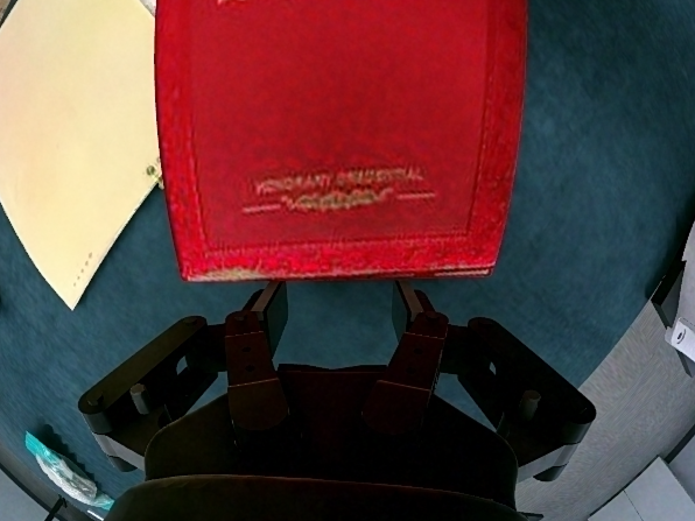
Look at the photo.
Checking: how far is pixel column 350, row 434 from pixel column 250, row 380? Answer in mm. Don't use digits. Twenty-six millimetres.
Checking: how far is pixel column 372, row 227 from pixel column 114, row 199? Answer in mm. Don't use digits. One hundred seventy-two millimetres.
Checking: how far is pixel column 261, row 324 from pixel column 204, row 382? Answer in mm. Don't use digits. Thirty-one millimetres.
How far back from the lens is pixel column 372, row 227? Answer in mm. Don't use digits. One hundred thirty-six millimetres.
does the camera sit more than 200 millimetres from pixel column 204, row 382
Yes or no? No.
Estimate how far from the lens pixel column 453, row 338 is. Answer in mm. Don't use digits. One hundred five millimetres.
